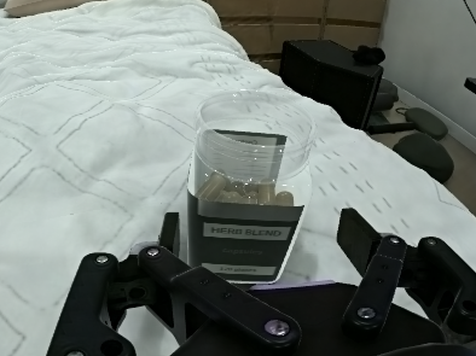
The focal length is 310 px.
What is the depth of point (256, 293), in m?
0.090
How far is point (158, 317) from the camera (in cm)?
10.5
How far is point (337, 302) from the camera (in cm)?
8.3
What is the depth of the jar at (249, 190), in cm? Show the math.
Physical span ≈ 12.3 cm
Endpoints: (242, 283), (257, 89)
Apparent span = √((257 − 242)² + (283 − 89)²) = 195 px
Depth = focal length × physical span / apparent span = 310 × 12.3 / 195 = 19.6 cm
